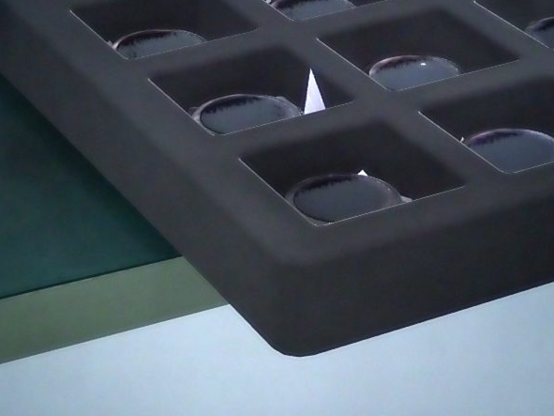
Prompt: Please tell me whether the surface at (x=77, y=10) or the surface at (x=173, y=162) is farther from the camera.
Response: The surface at (x=77, y=10).

Prompt: What's the depth to the surface at (x=37, y=170)? No need to be exact.
Response: 76 cm.

Prompt: How far does the surface at (x=323, y=71) lie from the point of view of this shot? No need to be exact.
Response: 75 cm.

